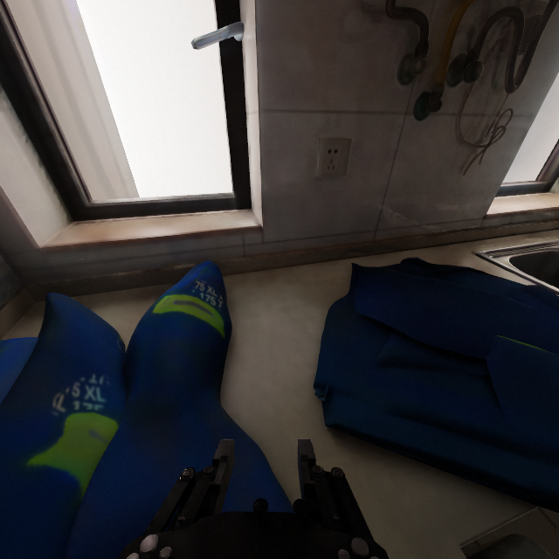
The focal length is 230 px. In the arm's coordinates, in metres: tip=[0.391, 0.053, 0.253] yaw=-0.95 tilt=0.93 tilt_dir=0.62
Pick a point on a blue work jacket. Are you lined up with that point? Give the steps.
Blue work jacket: pixel (459, 393)
Spot straight below the gripper: (270, 517)
Gap right in the picture: about 0.287 m
Gap up in the picture: about 0.138 m
Picture right, in the arm's axes = (cos(yaw), sin(yaw)) = (cos(-0.95), sin(-0.95)) = (0.582, -0.813)
Picture up, in the arm's axes = (-sin(yaw), cos(yaw)) = (0.813, 0.582)
Move = gap right * picture right + gap up * picture up = 0.287 * (0.582, -0.813) + 0.138 * (0.813, 0.582) = (0.279, -0.153) m
Goal = tip + move = (0.391, 0.053) + (0.279, -0.153) = (0.670, -0.100) m
Length of the move = sqrt(0.279^2 + (-0.153)^2) = 0.318 m
Lined up (within 0.02 m)? 0.318 >= 0.02, so no
